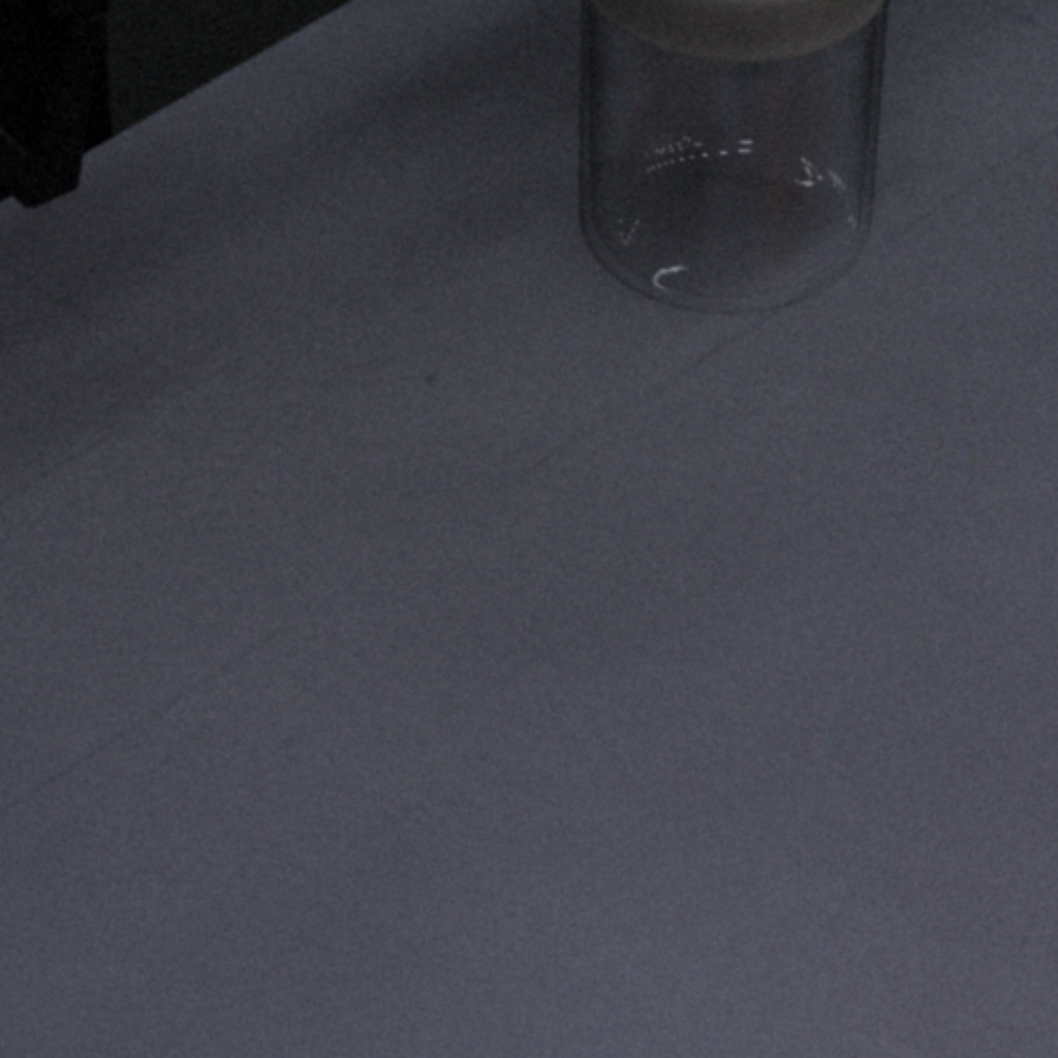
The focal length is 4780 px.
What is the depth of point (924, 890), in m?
1.168
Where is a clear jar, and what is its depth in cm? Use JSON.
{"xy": [789, 165], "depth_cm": 130.2}
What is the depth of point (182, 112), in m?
1.412
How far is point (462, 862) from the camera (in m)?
1.175
